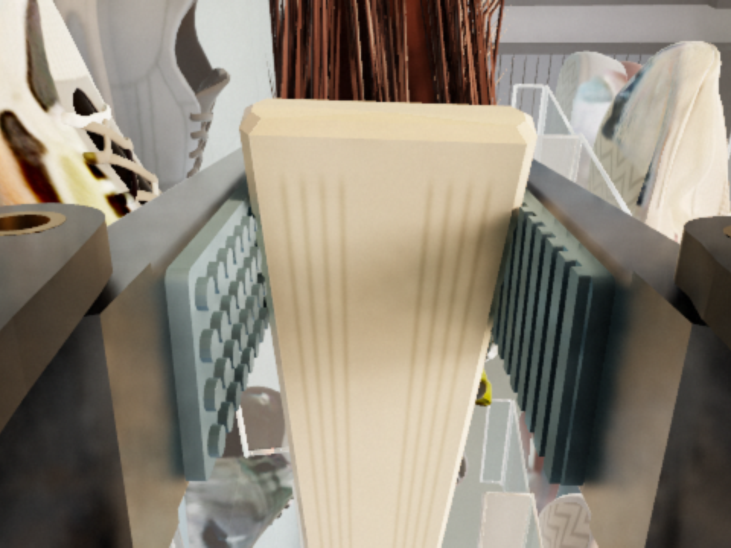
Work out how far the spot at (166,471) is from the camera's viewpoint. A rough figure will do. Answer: 2 inches
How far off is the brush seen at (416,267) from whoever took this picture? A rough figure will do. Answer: 3 inches
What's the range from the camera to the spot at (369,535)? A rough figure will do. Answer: 6 inches
